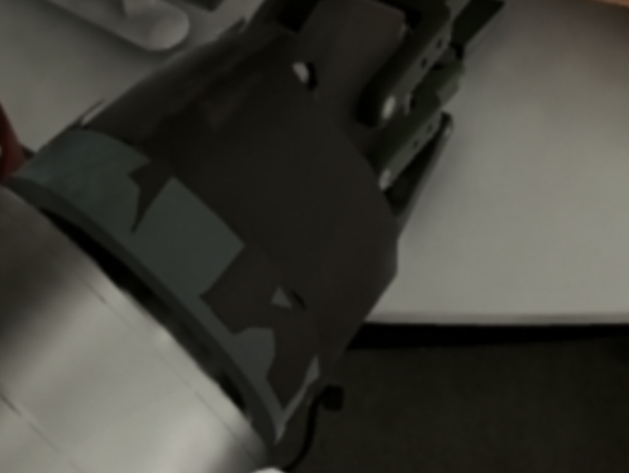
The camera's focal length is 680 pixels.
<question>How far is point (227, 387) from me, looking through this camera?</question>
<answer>roughly 117 mm</answer>
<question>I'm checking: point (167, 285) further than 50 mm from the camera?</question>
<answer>yep</answer>
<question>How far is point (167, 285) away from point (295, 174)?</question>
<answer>roughly 32 mm</answer>
